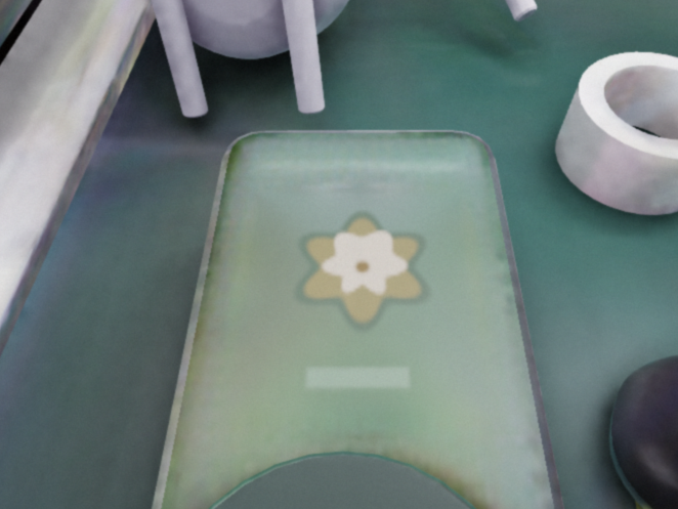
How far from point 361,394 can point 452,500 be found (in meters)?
0.026

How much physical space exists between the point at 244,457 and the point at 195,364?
23 mm

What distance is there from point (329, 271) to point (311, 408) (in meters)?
0.033

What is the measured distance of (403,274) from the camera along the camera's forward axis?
12.8 cm

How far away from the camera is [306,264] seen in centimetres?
13.0

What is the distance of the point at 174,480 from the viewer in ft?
0.332

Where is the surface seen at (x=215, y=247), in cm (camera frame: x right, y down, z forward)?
(-2.9, -0.2, 13.4)

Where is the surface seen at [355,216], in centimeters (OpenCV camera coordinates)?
(0.4, -0.9, 13.9)

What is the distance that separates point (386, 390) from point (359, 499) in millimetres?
22

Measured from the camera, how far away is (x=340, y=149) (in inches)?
6.06

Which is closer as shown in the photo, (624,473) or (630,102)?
(624,473)

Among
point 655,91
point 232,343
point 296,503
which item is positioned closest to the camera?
point 296,503

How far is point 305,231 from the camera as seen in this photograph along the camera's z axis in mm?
136

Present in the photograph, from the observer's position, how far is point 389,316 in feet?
0.397

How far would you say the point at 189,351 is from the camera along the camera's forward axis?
0.386 ft

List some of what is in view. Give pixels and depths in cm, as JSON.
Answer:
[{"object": "white tape roll", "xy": [627, 165], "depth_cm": 17.9}]

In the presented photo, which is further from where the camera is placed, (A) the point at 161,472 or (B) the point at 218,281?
(B) the point at 218,281

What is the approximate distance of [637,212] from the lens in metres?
0.191
